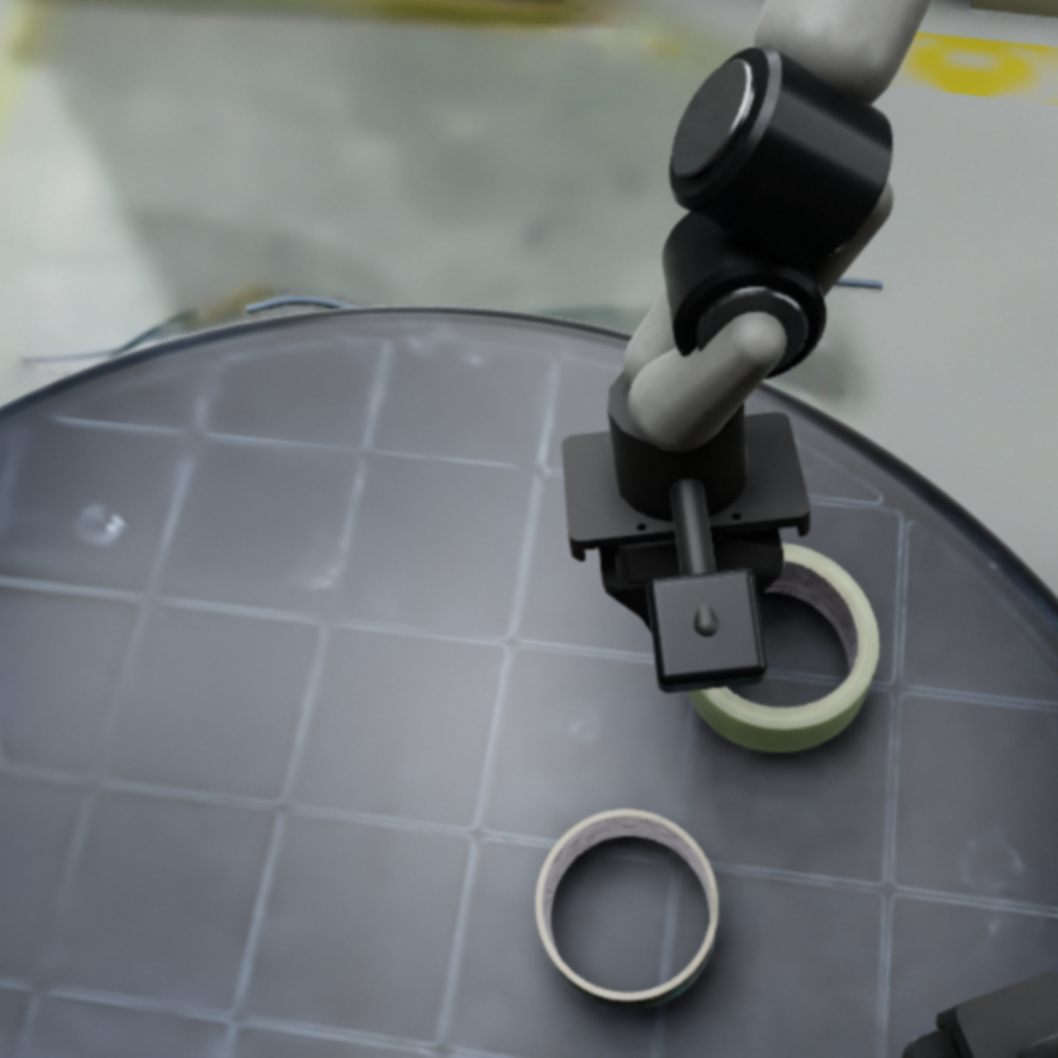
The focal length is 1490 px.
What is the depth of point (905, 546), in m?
0.811
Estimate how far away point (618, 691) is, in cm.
78.7
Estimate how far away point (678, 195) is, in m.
0.532
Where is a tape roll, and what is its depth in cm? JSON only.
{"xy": [572, 847], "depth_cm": 72.4}
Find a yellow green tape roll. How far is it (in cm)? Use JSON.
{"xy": [726, 712], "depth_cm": 72.9}
